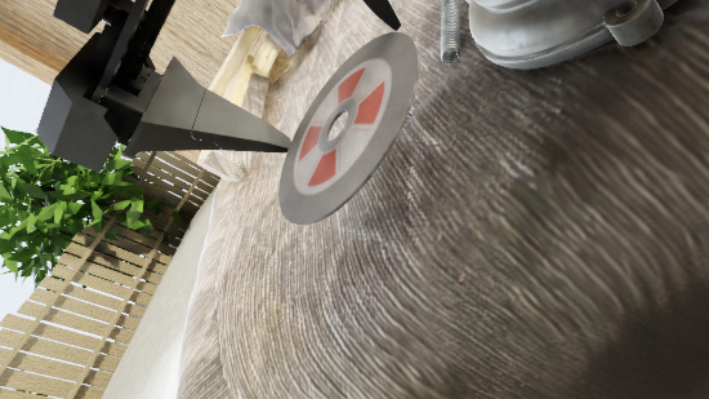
Question: Measured from the camera, is the point at x=695, y=146 farther than the steel coil spring at x=451, y=18?
Answer: no

Question: distance camera the pale plank at x=264, y=57
In centimetres, please.
Answer: 61.6 centimeters

Question: quick q: the grey grinding disc at x=339, y=176 farther from cam than the point at x=607, y=331?
Answer: no

Question: I'm wondering how far the grey grinding disc at x=339, y=176 is from the steel coil spring at x=451, y=18. In centimetres, please.
Answer: 16.0 centimeters

Question: I'd like to know the distance between the point at x=607, y=331 and the pale plank at x=264, y=57. In centimetres, please.
Answer: 60.6 centimeters

Question: How far apart, point to point, are the point at x=458, y=213 and the point at x=592, y=177 in centimetres?
Answer: 5.7 centimeters

Question: How far is the point at x=361, y=199 from me, looking through this camera in centimetres?
Answer: 23.1 centimeters

Question: Say whether the point at x=592, y=177 sits closer to the lens than the point at x=453, y=318 does.
Answer: yes

